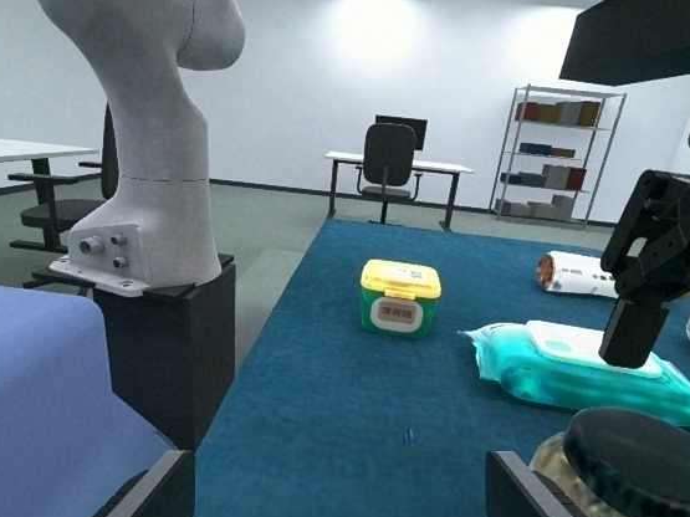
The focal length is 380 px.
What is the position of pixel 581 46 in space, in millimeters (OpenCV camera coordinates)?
(95, -86, 155)

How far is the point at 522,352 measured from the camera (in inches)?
14.11

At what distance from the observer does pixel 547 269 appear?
62.6 cm

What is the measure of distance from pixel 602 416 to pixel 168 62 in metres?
0.49

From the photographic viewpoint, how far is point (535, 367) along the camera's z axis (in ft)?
1.12

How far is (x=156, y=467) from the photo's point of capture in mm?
100

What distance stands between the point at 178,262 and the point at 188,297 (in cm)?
4.8

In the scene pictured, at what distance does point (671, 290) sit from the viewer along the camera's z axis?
19.7 cm

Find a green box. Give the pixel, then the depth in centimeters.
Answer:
[394, 297], 42.5 centimeters

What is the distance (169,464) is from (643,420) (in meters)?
0.23

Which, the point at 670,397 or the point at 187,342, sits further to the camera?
the point at 187,342

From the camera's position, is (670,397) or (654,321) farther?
(670,397)

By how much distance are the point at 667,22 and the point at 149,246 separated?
0.50 meters

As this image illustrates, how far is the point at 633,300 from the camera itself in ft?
0.66

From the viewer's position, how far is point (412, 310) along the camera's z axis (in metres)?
0.43

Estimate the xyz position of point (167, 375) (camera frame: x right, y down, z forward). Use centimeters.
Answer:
(-24.9, 16.4, 53.4)

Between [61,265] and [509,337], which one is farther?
[61,265]

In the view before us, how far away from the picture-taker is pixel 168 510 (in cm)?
9.5
